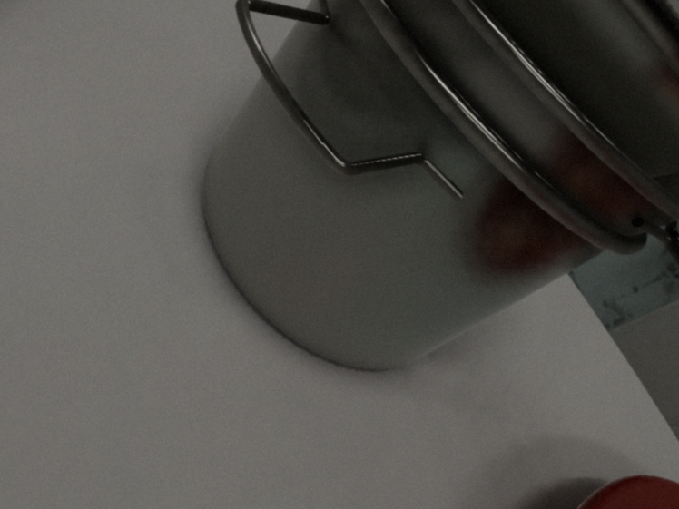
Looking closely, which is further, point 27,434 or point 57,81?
point 57,81

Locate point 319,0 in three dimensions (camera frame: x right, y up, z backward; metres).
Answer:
(-0.004, 0.047, -0.078)

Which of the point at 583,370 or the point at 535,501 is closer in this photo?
the point at 535,501

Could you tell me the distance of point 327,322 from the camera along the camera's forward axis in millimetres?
98

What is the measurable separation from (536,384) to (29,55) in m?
0.18

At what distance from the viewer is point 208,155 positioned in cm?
12.3

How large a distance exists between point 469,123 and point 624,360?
225 mm

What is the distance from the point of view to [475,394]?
0.449ft

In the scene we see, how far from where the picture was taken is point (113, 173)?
0.10 meters

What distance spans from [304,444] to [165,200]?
0.06 metres

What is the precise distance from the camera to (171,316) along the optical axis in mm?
94

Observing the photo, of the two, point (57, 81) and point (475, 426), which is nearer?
point (57, 81)

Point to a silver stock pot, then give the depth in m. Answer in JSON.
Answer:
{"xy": [320, 201], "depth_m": 0.082}

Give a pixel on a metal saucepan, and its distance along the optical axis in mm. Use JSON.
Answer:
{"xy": [499, 72], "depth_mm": 55}

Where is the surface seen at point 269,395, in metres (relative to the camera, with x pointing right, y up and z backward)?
(-0.014, -0.030, -0.097)

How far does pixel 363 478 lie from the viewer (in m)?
0.10

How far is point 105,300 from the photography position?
8.8 centimetres

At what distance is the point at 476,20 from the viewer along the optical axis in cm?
5.1
